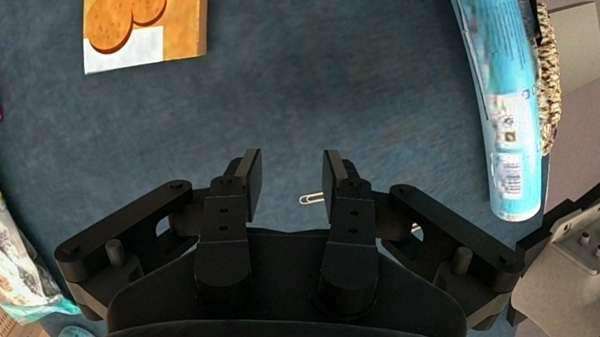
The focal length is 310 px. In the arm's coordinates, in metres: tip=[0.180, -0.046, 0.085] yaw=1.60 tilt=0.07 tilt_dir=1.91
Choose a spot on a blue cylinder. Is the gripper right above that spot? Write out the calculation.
Blue cylinder: at (505, 141)
Going straight down, the gripper lands at: (286, 128)
Offset right in the picture ≈ 0.169 m
Offset up in the picture ≈ 0.002 m
Picture right, in the arm's axes = (cos(yaw), sin(yaw)) = (cos(1.60), sin(1.60)) = (-0.029, 1.000)
Picture up, in the arm's axes = (-sin(yaw), cos(yaw)) = (-1.000, -0.029)
Move = offset right × picture right + offset up × picture up = 0.169 × (-0.029, 1.000) + 0.002 × (-1.000, -0.029) = (-0.007, 0.169) m
Goal = tip + move = (0.180, -0.046) + (-0.007, 0.169) = (0.173, 0.123) m
Distance to move = √((-0.007)² + 0.169²) = 0.169 m
Lined up (within 0.02 m)? 0.169 ≥ 0.02, so no
